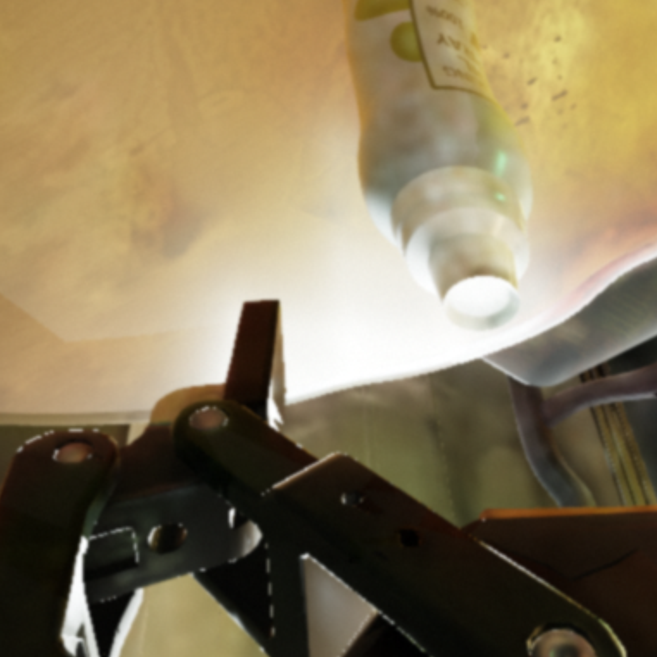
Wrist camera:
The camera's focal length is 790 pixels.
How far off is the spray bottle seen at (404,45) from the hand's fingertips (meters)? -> 0.121 m
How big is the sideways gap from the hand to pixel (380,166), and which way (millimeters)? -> left: 17 mm
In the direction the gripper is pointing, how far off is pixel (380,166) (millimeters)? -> 69 mm
